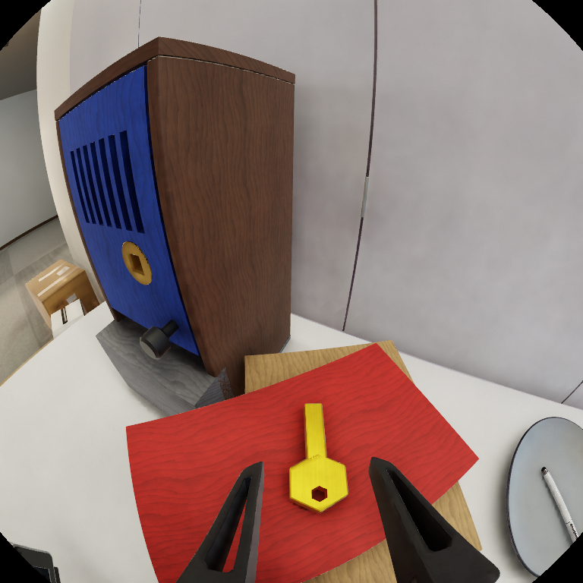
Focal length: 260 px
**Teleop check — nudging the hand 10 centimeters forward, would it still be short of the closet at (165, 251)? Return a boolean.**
false

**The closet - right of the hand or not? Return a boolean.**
false

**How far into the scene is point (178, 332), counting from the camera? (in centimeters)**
Point (178, 332) has a depth from the camera of 18.1 centimeters.

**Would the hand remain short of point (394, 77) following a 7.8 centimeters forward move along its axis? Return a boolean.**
true

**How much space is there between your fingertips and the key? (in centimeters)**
The straight-line distance between the gripper tips and the key is 3.4 centimeters.

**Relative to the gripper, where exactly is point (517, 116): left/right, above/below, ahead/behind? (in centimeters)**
Relative to the jaws and in their own frame, point (517, 116) is 19.3 centimeters to the right, 22.5 centimeters up and 7.0 centimeters forward.

